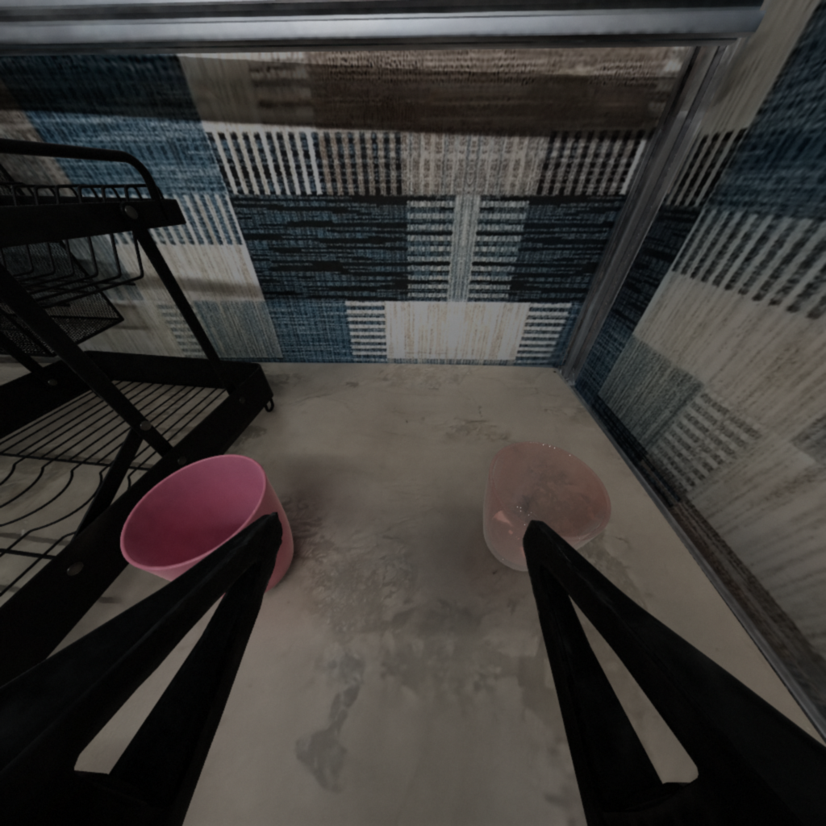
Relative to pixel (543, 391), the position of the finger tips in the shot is lower.
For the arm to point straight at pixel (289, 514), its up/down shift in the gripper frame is 138 mm down.
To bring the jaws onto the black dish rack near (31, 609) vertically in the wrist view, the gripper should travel 101 mm down.
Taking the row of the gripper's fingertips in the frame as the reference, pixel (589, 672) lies below it.
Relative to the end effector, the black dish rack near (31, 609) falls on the left.
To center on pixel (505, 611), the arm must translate right.
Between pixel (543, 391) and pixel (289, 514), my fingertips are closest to pixel (289, 514).
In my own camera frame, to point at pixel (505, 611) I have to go down.
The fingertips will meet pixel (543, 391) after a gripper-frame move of 213 mm right, 94 mm down and 334 mm forward.
